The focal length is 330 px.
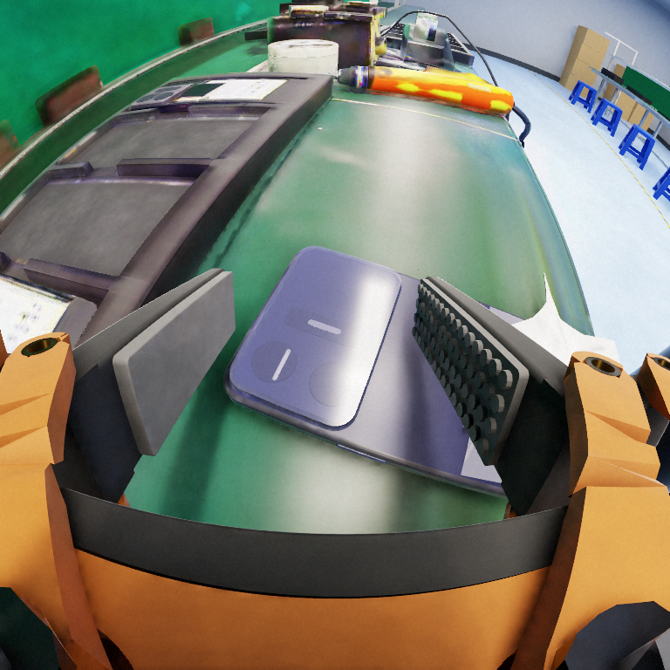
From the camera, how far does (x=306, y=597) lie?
0.016 metres

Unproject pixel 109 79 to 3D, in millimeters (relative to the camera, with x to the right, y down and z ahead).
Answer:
(-427, -483, 393)

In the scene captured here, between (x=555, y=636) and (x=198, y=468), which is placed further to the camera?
(x=198, y=468)

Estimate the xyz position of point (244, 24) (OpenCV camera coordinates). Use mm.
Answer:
(-296, -1017, 726)

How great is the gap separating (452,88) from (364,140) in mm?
163

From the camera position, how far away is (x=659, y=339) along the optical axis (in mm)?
1040

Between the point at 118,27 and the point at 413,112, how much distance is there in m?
0.612

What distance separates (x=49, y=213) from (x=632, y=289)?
1978mm

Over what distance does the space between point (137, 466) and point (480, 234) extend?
0.668 ft

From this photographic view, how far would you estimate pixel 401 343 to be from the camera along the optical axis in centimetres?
12.4

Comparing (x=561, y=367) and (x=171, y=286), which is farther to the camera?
(x=171, y=286)

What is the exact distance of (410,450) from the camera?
10.3 cm

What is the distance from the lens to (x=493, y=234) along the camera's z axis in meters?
0.176

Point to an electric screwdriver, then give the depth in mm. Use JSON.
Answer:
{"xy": [501, 101], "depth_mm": 276}

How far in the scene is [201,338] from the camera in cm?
7.6

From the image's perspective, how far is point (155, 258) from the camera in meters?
0.122

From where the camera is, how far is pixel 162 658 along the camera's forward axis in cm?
1.0

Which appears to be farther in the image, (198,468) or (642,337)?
(642,337)
